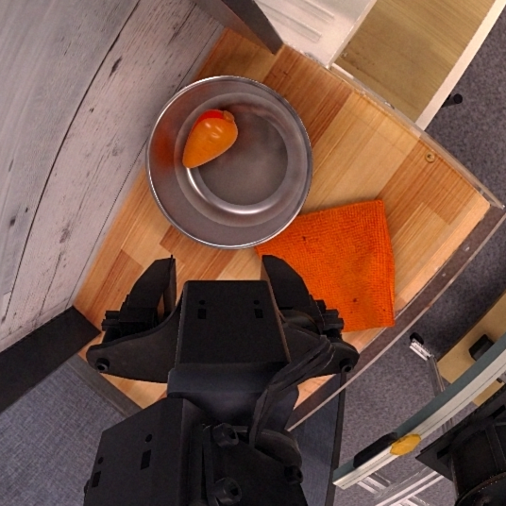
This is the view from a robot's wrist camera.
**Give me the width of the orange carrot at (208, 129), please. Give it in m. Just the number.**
0.030

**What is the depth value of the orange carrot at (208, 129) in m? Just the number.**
0.258

